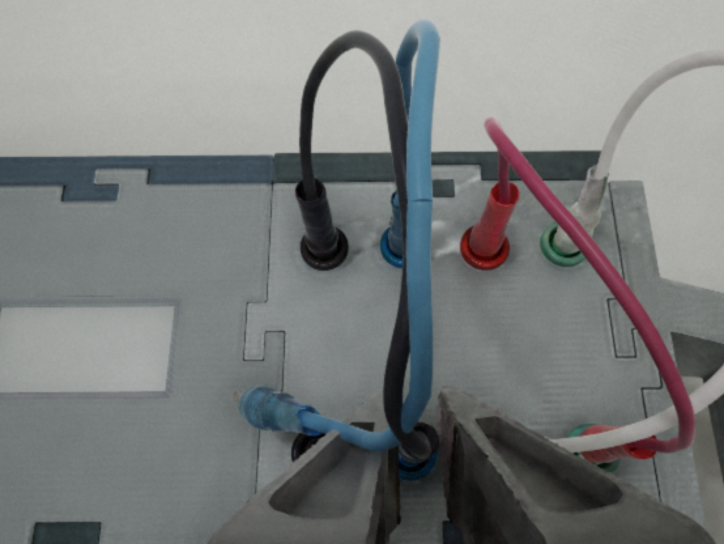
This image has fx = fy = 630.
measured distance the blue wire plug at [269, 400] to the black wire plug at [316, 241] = 5.1 centimeters.
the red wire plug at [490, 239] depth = 16.6 centimeters.
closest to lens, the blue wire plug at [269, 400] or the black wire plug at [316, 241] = The blue wire plug.
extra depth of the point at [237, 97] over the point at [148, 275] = 12.7 centimeters.
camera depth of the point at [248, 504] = 8.5 centimeters.
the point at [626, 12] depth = 31.9 centimeters.
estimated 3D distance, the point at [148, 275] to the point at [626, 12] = 27.4 centimeters.
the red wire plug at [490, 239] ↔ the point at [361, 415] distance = 6.7 centimeters.
